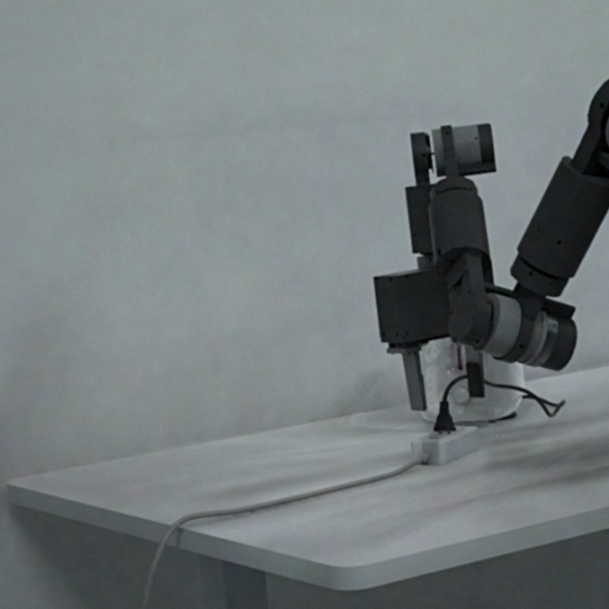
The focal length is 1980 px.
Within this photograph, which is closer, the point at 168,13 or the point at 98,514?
the point at 98,514

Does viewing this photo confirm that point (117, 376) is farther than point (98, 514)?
Yes

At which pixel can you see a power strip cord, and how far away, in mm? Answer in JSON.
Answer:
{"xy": [307, 495], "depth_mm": 2380}

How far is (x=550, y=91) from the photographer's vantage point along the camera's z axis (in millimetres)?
3228

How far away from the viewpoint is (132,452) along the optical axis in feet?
9.181

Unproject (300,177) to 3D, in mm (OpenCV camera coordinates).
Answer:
(-5, -189, 2949)

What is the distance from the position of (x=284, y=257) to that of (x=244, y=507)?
2.256 ft

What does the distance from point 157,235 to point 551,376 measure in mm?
784

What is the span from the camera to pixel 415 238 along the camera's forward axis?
8.041 feet

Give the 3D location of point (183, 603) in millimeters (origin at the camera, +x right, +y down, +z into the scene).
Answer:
(-173, 429, 2856)

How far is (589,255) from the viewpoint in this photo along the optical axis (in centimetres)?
328.8

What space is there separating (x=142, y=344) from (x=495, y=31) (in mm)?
809

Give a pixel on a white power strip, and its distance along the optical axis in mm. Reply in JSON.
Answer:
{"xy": [448, 452], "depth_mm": 2543}

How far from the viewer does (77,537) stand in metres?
2.753

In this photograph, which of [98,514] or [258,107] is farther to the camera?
[258,107]

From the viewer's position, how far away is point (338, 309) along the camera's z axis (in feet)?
9.831

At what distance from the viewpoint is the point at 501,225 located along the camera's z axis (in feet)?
10.421

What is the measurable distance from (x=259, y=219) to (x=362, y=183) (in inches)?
7.79

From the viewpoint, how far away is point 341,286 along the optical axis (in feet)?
9.836
